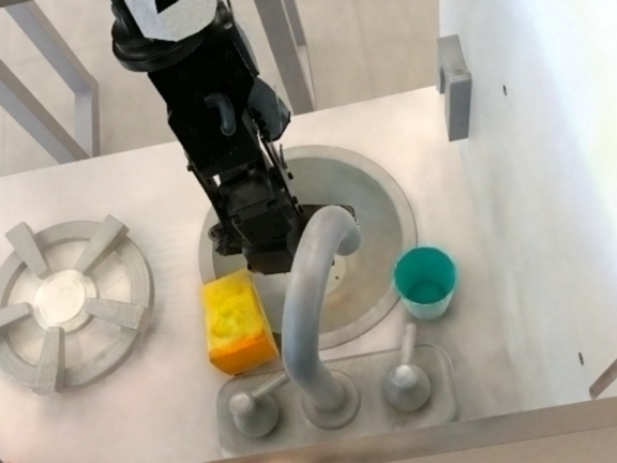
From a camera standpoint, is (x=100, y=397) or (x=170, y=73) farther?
(x=100, y=397)

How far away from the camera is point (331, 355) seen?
0.519 m

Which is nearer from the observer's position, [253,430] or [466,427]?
[466,427]

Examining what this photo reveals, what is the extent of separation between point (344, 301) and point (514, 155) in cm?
26.4

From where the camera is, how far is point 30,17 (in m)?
1.067

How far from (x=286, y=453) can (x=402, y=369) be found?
0.832ft

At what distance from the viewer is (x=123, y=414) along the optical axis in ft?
1.732

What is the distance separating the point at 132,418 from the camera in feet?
1.725

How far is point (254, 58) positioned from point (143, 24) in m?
0.067

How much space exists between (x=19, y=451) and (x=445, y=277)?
320mm

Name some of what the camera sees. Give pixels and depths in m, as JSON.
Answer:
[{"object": "teal cup", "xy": [424, 266], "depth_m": 0.507}, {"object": "spout", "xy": [318, 382], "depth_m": 0.404}, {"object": "tap handle", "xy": [249, 405], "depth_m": 0.454}]

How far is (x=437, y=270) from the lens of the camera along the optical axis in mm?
507

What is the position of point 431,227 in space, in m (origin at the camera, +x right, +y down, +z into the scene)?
(0.089, -0.003, 0.543)

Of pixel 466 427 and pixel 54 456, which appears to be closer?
pixel 466 427

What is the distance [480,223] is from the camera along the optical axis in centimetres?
51.8

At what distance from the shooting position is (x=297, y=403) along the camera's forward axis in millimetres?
497

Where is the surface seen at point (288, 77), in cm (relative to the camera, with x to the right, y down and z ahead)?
(-2.6, -20.5, 100.4)

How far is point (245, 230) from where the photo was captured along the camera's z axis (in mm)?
433
